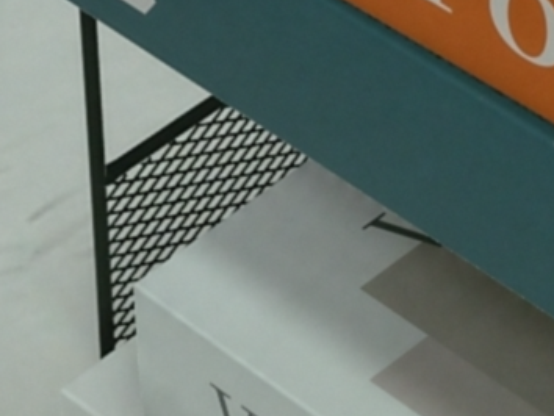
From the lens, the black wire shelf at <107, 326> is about 780 millimetres away.
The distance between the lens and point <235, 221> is 738 millimetres.
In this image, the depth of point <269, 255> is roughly 730 millimetres.
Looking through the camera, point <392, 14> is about 610 millimetres away.
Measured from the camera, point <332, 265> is 728 millimetres away.
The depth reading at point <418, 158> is 622 millimetres.
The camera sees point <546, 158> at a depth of 594 millimetres.
